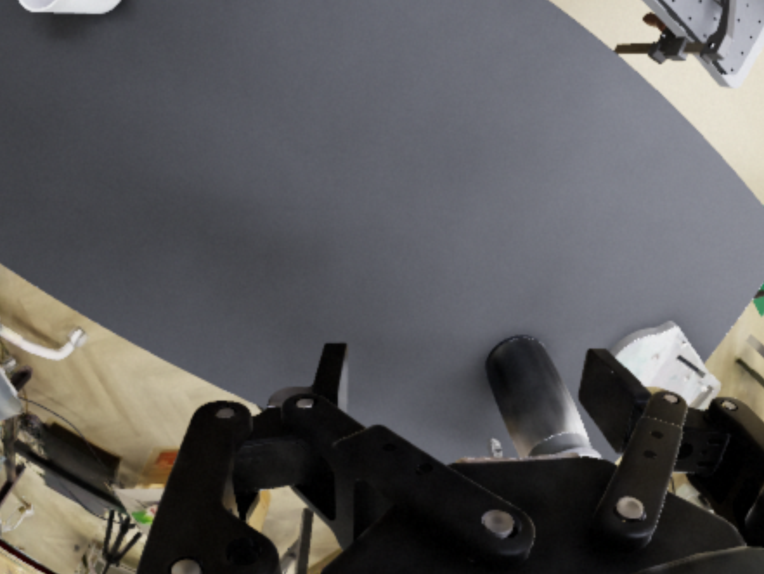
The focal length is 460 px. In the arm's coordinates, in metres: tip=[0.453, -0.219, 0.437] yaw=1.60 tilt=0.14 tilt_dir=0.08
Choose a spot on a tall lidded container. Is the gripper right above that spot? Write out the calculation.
Tall lidded container: at (544, 401)
Spot straight below the gripper: (403, 166)
Offset right in the image: about 0.170 m
Offset up in the image: about -0.231 m
Image right, in the arm's axes = (cos(yaw), sin(yaw)) = (cos(1.60), sin(1.60)) = (-0.029, 1.000)
Image up, in the arm's axes = (-sin(yaw), cos(yaw)) = (-1.000, -0.029)
Move = offset right * image right + offset up * image up = 0.170 * (-0.029, 1.000) + (-0.231) * (-1.000, -0.029) = (0.226, 0.177) m
New position = tip + move = (0.453, -0.219) + (0.226, 0.177) = (0.679, -0.042) m
Distance to move = sqrt(0.226^2 + 0.177^2) = 0.287 m
Lined up (within 0.02 m)? 0.287 >= 0.02, so no
